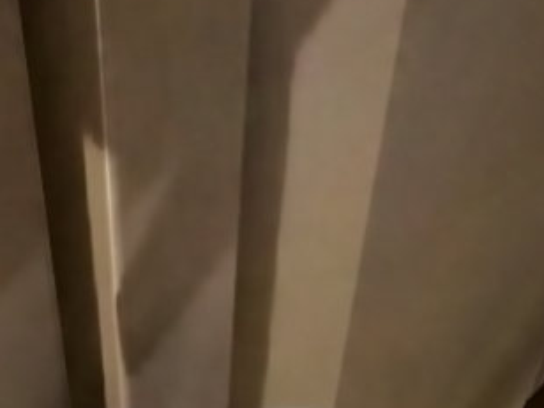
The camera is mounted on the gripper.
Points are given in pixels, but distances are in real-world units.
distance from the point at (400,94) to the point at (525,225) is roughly 9.4 centimeters
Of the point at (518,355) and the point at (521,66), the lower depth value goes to the point at (521,66).
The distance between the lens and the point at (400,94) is 16.0 centimeters.
